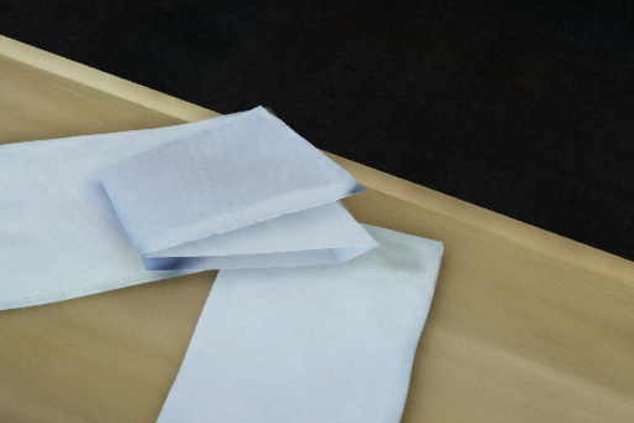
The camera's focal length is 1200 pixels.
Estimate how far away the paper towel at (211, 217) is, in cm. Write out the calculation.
Real size ≈ 11.3 cm
Edge pixels: (135, 247), (342, 168)
Size in the image = √((342 − 135)² + (247 − 168)²) = 222 px
Depth = focal length × real size ÷ size in the image = 1200 × 11.3 ÷ 222 = 61.1 cm
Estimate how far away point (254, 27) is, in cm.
205.1
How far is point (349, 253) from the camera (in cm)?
62.8
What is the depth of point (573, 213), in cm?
180.0
